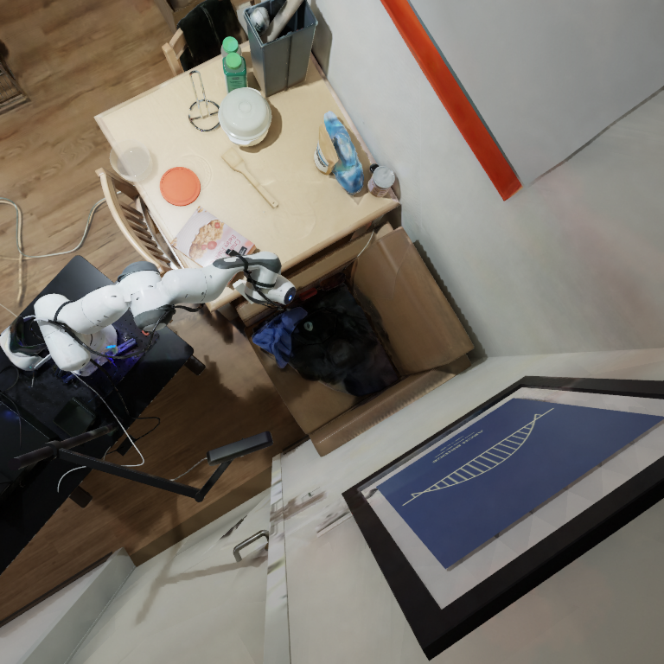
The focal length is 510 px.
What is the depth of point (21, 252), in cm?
268.0
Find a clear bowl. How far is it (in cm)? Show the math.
Pixel: (125, 154)
Endpoints: (118, 173), (145, 146)
Apparent size = √((145 - 118)² + (173 - 146)²) = 38 px
Physical size ≈ 15.3 cm
Distance = focal length × physical size / apparent size = 510 × 15.3 / 38 = 205.3 cm
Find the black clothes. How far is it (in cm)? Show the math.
Pixel: (369, 363)
Endpoints: (294, 369), (371, 327)
Apparent size = √((371 - 294)² + (369 - 327)²) = 88 px
Physical size ≈ 40.1 cm
Distance = focal length × physical size / apparent size = 510 × 40.1 / 88 = 232.4 cm
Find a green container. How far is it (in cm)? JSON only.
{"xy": [235, 69], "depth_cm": 191.3}
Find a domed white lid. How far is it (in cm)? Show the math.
Pixel: (250, 111)
Endpoints: (218, 114), (271, 114)
Apparent size = 271 - 218 = 53 px
Physical size ≈ 20.2 cm
Distance = focal length × physical size / apparent size = 510 × 20.2 / 53 = 194.4 cm
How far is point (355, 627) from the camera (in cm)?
79.7
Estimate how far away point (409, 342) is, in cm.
220.2
